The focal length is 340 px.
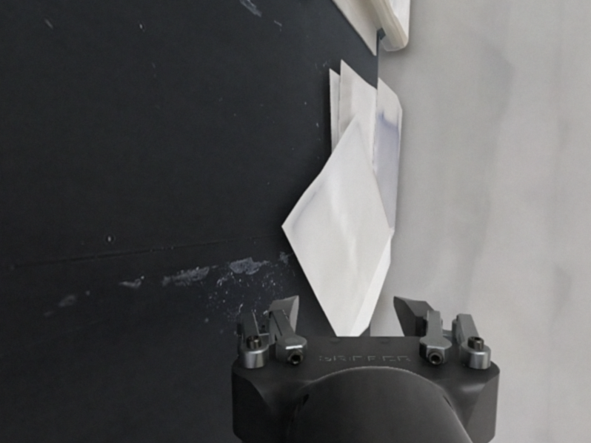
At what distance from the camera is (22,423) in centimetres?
12.4

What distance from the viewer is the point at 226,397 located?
21.3 cm

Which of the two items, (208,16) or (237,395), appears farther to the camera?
(208,16)

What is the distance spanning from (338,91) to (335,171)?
0.258ft

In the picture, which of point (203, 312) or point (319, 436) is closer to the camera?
point (319, 436)

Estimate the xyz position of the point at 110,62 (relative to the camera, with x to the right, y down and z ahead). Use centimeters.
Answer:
(-7.3, -6.3, 15.0)

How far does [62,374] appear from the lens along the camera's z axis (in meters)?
0.135

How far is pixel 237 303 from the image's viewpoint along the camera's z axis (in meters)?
0.220

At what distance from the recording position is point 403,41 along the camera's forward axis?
436 millimetres

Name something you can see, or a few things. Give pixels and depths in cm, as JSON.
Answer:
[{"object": "white folded paper", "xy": [349, 264], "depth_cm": 33.4}]

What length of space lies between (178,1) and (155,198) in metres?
0.096

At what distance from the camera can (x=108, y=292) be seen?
150mm

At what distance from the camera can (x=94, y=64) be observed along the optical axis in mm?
145

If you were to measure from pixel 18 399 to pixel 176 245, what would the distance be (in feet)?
0.268

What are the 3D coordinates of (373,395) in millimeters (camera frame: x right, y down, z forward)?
(18, 40, 76)

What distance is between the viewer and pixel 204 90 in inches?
7.63

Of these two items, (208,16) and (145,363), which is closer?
(145,363)
